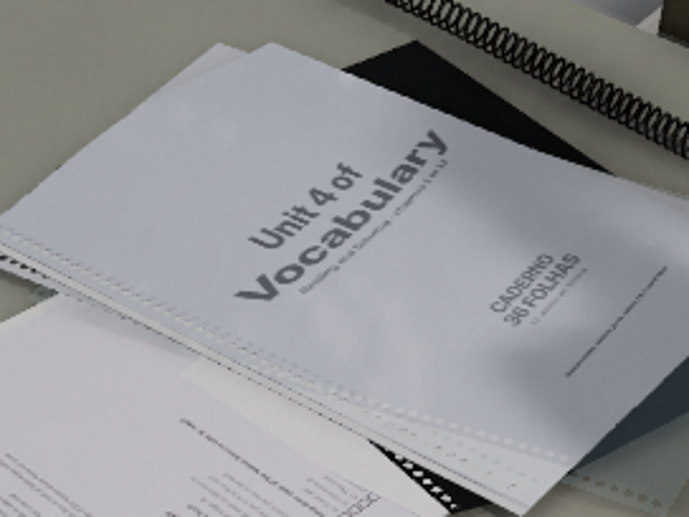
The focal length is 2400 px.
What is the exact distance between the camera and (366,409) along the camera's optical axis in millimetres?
985

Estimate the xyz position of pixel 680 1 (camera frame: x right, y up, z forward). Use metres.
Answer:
(0.172, 0.132, 1.229)

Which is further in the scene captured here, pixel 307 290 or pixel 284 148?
pixel 284 148

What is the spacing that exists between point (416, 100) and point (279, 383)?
0.232 meters

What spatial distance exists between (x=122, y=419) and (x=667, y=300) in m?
0.244

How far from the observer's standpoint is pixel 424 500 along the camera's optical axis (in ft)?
3.099

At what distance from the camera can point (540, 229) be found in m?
1.078

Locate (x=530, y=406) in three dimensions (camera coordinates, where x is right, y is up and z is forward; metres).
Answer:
(0.076, -0.061, 0.985)

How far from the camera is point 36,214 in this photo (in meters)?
1.089

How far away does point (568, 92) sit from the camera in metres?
1.175

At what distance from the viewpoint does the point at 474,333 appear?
101.7 centimetres

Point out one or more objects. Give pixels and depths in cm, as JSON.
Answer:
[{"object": "translucent plastic sheet", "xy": [649, 462], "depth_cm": 96.3}, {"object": "black cover sheet", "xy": [396, 67], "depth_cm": 120.5}]

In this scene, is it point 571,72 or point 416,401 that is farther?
point 571,72

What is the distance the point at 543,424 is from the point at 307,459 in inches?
3.85

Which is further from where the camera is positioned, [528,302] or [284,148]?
[284,148]

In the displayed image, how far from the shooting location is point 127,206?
108.8cm

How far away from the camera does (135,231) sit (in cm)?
107.5

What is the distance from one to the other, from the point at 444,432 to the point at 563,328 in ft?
0.270
